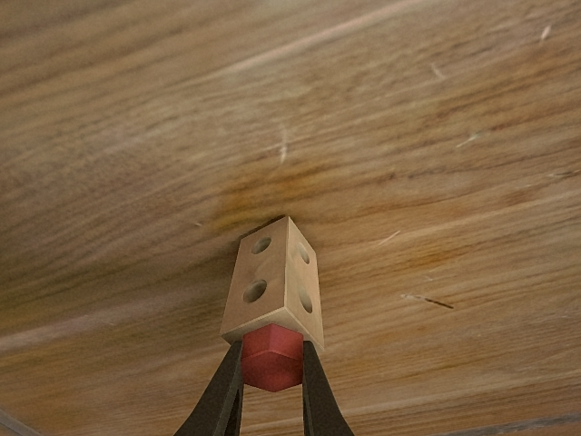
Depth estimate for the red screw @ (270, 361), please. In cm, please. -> About 10.8 centimeters from the camera.
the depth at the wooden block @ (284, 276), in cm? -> Looks like 12.5 centimeters.
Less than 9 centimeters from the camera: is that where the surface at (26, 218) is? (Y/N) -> N
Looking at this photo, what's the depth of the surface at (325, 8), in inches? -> The depth is 4.7 inches.
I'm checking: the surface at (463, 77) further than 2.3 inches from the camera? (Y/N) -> Y
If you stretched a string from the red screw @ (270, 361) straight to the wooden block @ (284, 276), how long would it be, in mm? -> It's about 31 millimeters.
